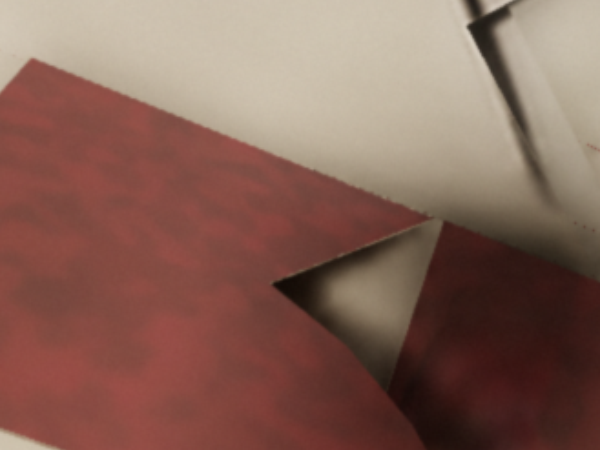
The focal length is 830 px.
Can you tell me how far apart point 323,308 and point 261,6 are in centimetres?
4.9

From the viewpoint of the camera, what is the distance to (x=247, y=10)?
0.437ft

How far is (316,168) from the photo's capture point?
0.448 feet

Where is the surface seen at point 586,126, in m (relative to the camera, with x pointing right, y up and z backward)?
(0.049, 0.017, -0.149)

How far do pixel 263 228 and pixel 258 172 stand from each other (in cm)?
1.5

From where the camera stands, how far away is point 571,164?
14.6cm

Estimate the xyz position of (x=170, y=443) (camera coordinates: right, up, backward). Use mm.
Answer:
(-12, -20, -75)

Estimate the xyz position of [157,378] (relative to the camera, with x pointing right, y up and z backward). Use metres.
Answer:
(-0.014, -0.015, -0.081)

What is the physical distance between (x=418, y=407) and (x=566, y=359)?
0.085 feet

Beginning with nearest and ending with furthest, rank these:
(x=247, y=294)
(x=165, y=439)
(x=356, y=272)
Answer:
(x=165, y=439) → (x=247, y=294) → (x=356, y=272)

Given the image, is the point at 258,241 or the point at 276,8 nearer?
the point at 258,241

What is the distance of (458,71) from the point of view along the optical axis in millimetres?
139

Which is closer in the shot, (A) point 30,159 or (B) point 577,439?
(A) point 30,159

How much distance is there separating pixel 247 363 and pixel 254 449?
0.038 ft

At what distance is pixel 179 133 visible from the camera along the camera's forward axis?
123 mm

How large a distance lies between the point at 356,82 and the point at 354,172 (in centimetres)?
1.4

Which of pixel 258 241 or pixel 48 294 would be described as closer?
pixel 48 294

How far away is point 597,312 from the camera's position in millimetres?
138

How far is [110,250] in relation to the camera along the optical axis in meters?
0.094

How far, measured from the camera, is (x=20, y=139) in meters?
0.104

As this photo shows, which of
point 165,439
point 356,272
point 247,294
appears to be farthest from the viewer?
point 356,272

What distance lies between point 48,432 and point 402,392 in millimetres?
71

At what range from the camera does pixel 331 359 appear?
95mm
